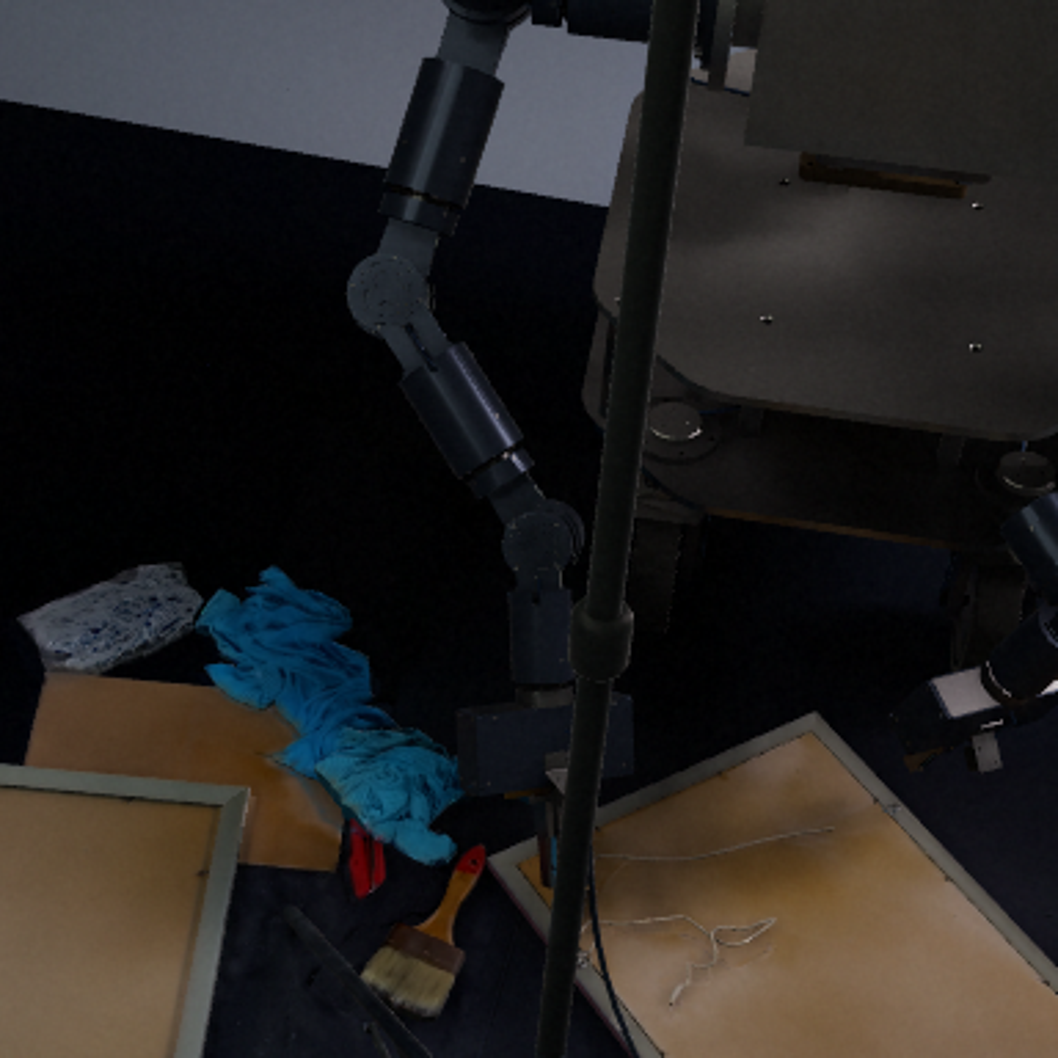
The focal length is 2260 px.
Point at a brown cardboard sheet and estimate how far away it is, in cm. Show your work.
Position in the image: (161, 750)
Edge pixels: (36, 711), (341, 813)
Size in the image = sqrt((341 - 36)**2 + (813 - 711)**2) = 322 px
True size ~ 33.6 cm
Depth = focal length * true size / size in the image = 2260 * 33.6 / 322 = 235.8 cm
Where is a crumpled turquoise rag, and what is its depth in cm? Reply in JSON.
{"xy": [381, 772], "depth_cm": 220.3}
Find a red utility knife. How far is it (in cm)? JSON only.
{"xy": [365, 883], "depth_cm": 214.9}
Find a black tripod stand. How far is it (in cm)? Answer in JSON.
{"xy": [646, 243], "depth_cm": 109.9}
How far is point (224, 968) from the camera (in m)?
2.089
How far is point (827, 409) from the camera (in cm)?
205.6
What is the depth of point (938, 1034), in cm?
202.2
